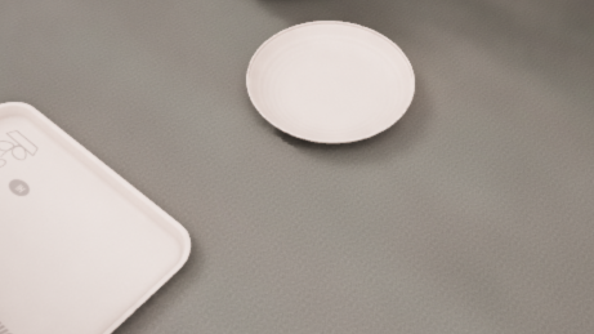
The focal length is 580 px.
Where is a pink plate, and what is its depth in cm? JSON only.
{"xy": [345, 75], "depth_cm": 74.0}
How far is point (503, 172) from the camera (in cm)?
67.3
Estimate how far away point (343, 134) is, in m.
0.676
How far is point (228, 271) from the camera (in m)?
0.571
